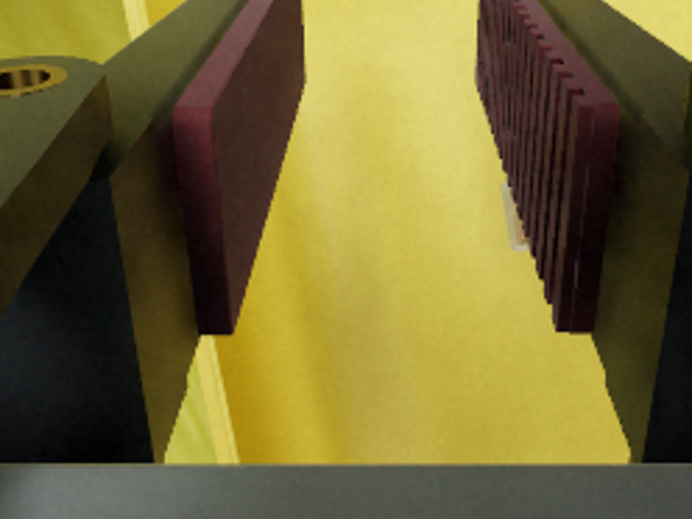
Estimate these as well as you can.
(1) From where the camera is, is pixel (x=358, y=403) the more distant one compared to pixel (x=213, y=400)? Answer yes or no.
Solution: yes
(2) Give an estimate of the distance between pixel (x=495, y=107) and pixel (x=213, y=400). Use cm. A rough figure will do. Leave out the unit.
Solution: 9
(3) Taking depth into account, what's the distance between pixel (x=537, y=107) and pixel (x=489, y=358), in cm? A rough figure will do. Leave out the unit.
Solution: 14
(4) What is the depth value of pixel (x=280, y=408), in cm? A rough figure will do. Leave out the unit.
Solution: 19
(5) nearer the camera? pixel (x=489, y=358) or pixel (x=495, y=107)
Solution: pixel (x=495, y=107)
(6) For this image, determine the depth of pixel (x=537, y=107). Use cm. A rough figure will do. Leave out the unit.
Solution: 8
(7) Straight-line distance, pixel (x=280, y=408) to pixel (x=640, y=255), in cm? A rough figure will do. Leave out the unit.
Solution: 14
